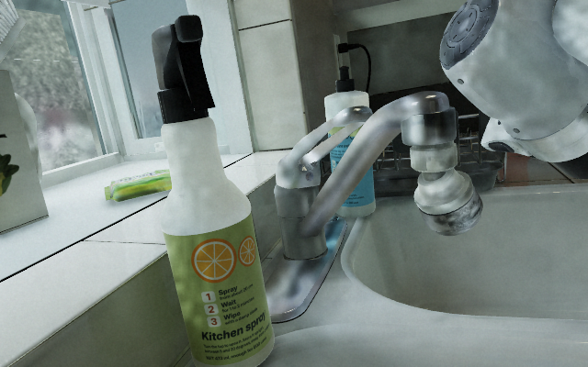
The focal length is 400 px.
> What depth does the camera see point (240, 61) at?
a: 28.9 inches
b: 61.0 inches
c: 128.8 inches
a
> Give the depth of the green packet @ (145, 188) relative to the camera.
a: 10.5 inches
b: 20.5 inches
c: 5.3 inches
b
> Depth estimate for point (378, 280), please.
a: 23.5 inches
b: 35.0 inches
a
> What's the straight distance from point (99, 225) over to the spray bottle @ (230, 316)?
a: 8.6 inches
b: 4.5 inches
a
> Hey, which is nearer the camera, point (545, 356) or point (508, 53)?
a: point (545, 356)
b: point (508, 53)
a
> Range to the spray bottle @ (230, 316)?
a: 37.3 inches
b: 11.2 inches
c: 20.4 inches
b
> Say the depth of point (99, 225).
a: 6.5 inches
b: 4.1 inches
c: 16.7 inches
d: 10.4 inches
c
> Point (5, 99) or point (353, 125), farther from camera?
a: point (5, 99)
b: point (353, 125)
a
